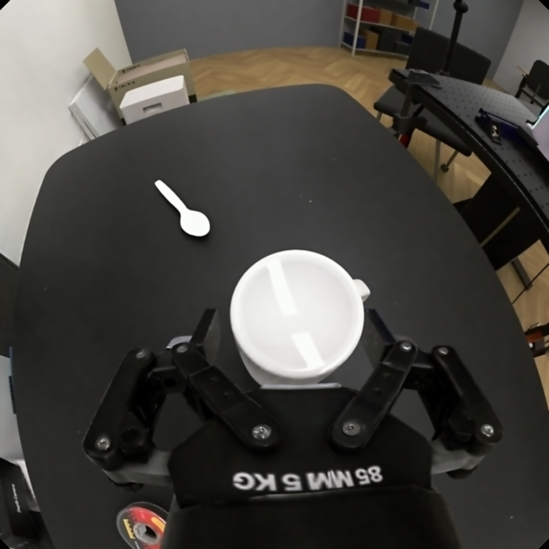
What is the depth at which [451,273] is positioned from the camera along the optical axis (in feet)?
0.919

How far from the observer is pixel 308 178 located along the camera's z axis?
34.3 centimetres

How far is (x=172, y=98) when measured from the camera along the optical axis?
40.34 inches

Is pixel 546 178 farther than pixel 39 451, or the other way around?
pixel 546 178

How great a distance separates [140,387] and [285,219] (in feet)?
0.851

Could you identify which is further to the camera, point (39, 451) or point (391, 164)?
point (391, 164)

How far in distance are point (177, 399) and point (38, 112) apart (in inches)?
54.47

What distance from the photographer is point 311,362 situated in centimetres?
11.9

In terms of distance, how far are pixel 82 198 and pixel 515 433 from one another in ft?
2.351

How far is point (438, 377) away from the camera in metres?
0.093

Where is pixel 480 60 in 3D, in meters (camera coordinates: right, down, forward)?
(1.107, -1.150, 0.754)

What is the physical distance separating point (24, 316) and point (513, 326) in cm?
68.2

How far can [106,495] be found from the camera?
0.549 ft

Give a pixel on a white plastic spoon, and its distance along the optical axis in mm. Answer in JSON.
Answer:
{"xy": [195, 225], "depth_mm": 307}

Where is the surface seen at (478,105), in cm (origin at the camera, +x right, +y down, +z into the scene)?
(44.1, -36.6, 36.0)

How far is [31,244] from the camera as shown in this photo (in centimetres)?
30.6

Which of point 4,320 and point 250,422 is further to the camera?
point 4,320

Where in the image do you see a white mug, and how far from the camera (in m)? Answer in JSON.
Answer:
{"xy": [275, 325], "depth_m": 0.127}

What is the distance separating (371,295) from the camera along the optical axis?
0.269 metres
